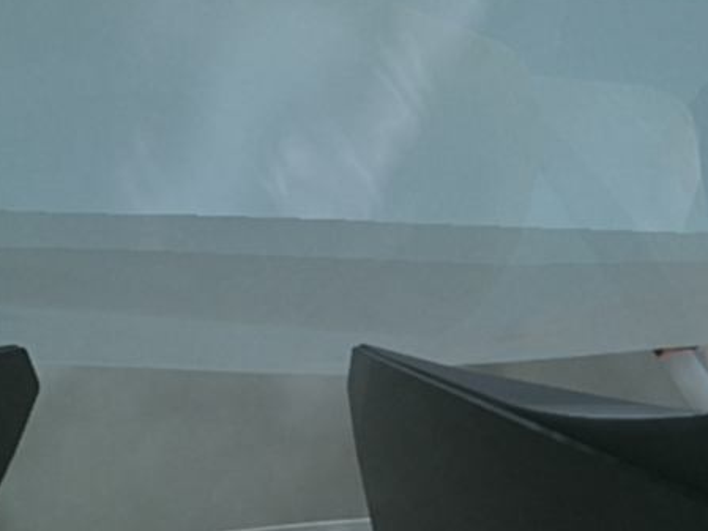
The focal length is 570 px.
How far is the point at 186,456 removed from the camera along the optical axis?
0.240 metres

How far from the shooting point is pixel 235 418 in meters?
0.252

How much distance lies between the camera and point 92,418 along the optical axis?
248 mm

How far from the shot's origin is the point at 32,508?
0.729 ft

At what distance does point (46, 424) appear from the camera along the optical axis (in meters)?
0.244

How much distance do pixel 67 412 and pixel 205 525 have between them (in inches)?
3.40

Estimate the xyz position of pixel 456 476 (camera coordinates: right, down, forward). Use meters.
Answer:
(0.009, 0.020, 0.054)

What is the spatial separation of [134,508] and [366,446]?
0.589 feet

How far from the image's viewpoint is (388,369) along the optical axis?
0.250 ft

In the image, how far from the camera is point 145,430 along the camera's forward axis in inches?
9.68

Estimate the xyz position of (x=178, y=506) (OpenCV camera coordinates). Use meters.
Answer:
(-0.074, 0.102, 0.227)

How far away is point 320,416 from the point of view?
0.255 meters

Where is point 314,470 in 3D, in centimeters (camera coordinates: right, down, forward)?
(-1.8, 8.8, 24.1)

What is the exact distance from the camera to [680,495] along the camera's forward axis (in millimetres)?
28

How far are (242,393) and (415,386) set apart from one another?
0.209 m
